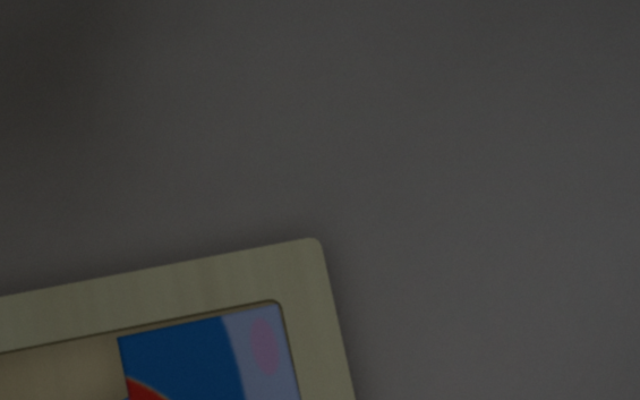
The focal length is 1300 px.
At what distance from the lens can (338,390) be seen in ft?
0.73

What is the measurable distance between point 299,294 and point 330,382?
0.02 m

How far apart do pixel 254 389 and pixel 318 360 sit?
0.01 meters

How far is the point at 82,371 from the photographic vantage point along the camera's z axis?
223mm

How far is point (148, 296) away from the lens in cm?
22.4

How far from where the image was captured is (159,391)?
220 millimetres

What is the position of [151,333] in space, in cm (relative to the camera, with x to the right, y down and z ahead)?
(-2.9, 2.3, 22.3)

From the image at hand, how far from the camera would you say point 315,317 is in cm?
22.6

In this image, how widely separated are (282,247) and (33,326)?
0.04 metres

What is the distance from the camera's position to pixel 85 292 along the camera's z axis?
0.733 ft

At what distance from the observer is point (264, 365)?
0.22 metres

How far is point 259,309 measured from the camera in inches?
8.87

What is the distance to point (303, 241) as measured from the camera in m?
0.23

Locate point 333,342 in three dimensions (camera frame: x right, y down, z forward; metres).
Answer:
(0.002, 0.025, 0.225)

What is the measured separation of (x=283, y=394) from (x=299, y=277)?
2.1cm

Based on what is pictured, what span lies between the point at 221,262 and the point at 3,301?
0.04 m

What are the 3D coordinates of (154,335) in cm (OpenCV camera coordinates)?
(-2.8, 2.3, 22.2)
